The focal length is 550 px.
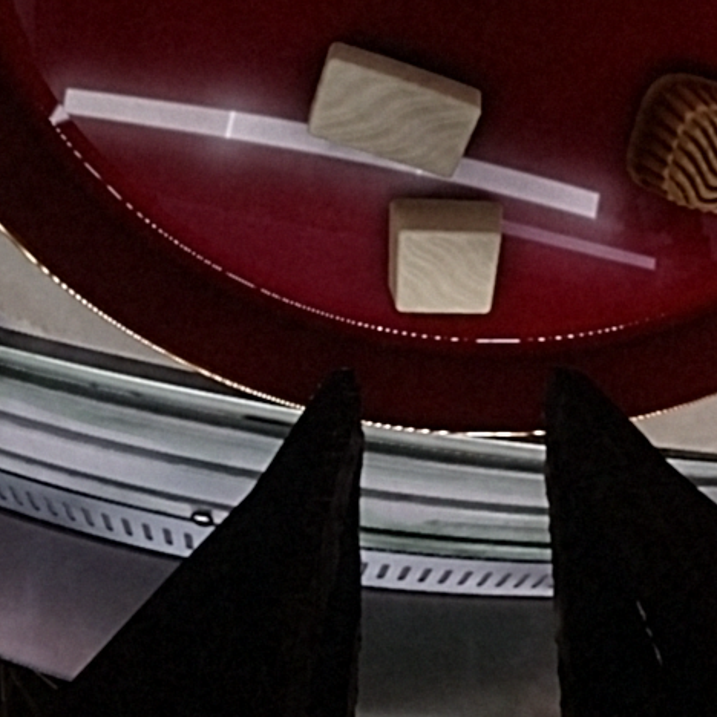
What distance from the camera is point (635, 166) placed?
0.116 metres

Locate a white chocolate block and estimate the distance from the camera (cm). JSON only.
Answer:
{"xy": [434, 244], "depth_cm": 12.4}

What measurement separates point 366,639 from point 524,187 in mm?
312

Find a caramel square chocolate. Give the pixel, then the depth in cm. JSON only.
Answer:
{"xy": [716, 152], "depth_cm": 9.6}

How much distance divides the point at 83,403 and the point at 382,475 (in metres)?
0.120

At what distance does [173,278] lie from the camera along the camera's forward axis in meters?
0.142

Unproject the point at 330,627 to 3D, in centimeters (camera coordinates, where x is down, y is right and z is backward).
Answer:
(4.2, -0.5, -7.9)

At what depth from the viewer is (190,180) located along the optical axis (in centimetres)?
13.0

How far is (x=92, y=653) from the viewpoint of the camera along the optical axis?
0.441 meters

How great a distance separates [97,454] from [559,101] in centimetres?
21.5

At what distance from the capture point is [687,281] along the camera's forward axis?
0.460 feet

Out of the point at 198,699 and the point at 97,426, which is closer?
the point at 198,699

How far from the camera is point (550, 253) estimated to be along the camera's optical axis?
0.138 m

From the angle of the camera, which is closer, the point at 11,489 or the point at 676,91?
the point at 676,91

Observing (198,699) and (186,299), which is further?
(186,299)

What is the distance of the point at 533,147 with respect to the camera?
0.119 metres

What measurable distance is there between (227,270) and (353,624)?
10.1 cm

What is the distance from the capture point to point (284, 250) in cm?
14.3

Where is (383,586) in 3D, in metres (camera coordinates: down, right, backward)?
(0.123, 0.012, -0.283)
